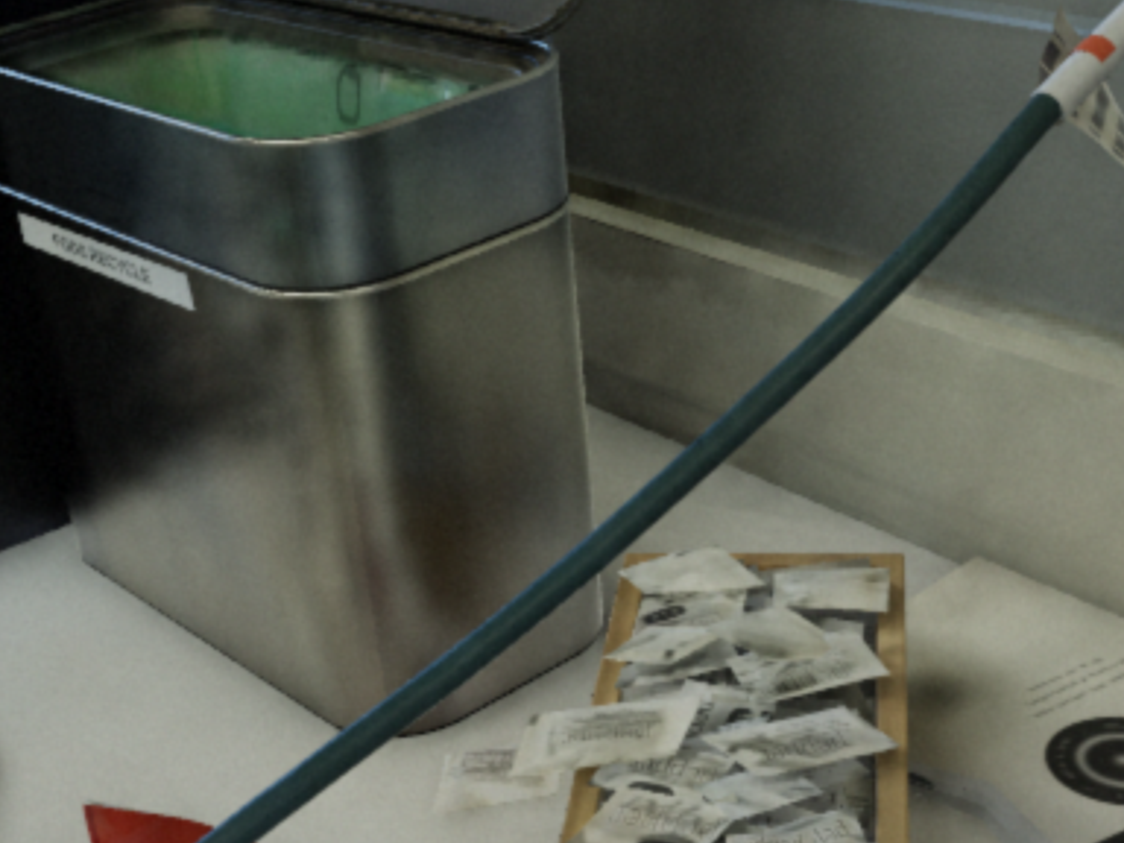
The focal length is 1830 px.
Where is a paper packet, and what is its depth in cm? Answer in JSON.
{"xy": [844, 662], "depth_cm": 52.0}
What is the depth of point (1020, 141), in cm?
44.3
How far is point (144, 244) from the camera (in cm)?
61.2
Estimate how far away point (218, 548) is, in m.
0.67
